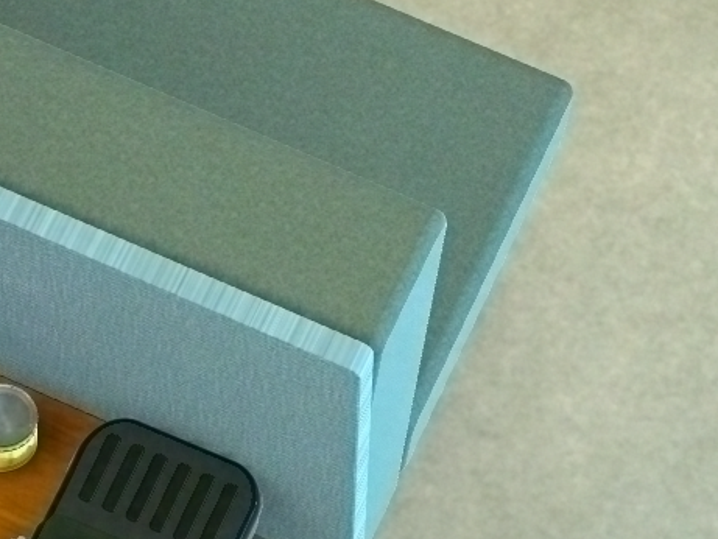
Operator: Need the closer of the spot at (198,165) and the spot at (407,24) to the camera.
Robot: the spot at (198,165)
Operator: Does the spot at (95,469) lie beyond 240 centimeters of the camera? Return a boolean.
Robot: true
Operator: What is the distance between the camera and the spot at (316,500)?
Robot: 420 centimeters
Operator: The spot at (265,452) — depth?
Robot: 416 centimeters
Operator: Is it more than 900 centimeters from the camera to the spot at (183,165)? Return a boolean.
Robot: false
